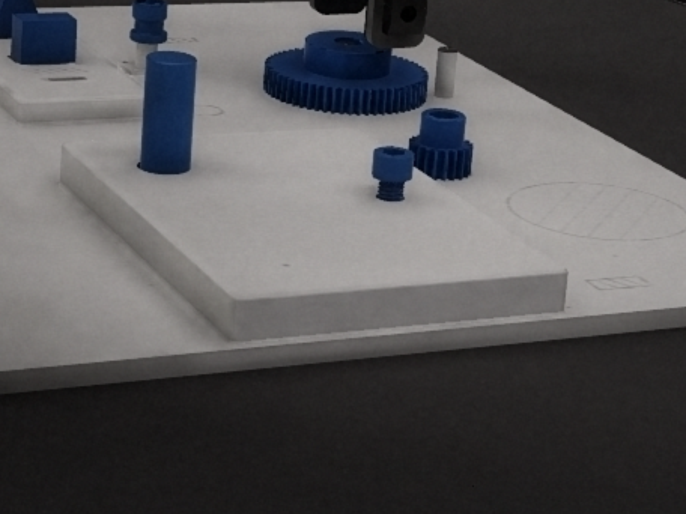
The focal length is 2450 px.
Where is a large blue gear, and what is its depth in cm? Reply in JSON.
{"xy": [294, 81], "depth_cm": 90.9}
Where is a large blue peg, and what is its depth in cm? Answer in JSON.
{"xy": [167, 125], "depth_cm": 76.6}
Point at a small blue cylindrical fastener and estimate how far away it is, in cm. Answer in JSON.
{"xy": [391, 169], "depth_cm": 75.9}
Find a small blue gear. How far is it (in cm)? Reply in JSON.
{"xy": [441, 157], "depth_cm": 83.6}
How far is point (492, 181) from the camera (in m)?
0.842
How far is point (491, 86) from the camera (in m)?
0.965
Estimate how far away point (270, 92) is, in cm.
92.3
